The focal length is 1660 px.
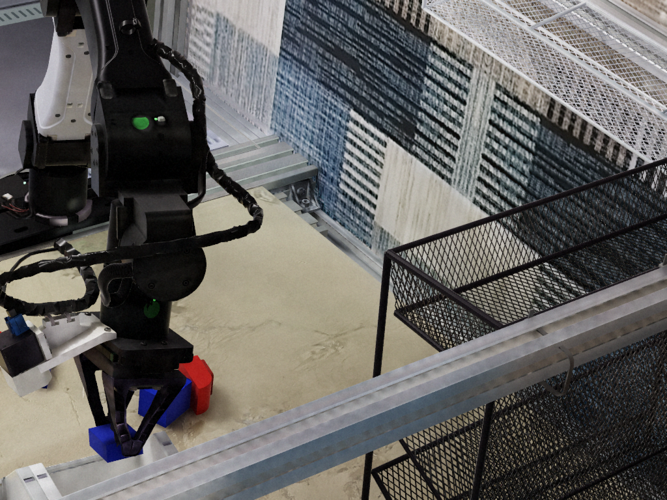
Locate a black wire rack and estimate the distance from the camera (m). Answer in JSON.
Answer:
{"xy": [479, 478], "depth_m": 1.135}

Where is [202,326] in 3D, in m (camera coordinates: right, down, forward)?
(-0.132, 0.077, 1.676)

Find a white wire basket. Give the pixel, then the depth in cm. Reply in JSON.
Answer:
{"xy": [621, 89], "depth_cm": 138.3}

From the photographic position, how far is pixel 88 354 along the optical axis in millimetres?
1358

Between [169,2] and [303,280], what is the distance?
1.583ft

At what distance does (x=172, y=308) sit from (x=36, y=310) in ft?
1.28

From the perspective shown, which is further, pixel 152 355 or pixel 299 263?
pixel 299 263

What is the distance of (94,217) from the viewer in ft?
5.90

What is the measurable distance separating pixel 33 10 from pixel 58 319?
991mm

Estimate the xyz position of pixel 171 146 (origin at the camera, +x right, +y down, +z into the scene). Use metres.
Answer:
(-0.127, -0.082, 1.302)

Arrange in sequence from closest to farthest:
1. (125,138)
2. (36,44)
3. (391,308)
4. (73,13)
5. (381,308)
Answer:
(381,308) < (125,138) < (73,13) < (391,308) < (36,44)

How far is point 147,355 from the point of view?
4.317 feet

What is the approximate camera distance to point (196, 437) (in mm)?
1533

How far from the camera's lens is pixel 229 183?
132.9 centimetres

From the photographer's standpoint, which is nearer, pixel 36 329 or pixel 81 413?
pixel 36 329

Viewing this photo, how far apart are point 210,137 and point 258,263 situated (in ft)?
0.88

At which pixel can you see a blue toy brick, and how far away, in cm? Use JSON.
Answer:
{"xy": [109, 449], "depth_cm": 135.6}

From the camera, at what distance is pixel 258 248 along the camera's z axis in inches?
71.10

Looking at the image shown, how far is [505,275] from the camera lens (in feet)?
4.04

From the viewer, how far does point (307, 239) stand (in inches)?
72.15
